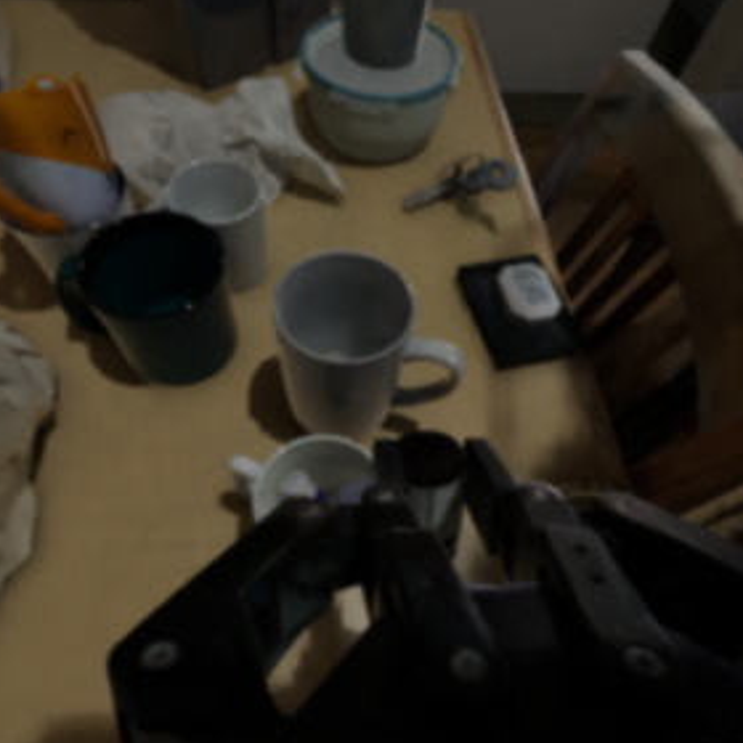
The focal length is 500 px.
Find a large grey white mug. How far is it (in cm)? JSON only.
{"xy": [351, 396], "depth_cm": 32.6}
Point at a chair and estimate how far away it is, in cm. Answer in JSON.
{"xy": [736, 234], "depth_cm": 39.5}
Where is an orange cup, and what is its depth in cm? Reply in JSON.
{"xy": [38, 134], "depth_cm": 33.5}
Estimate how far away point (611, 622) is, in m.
0.08
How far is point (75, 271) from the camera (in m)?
0.35
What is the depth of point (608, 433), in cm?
42.1
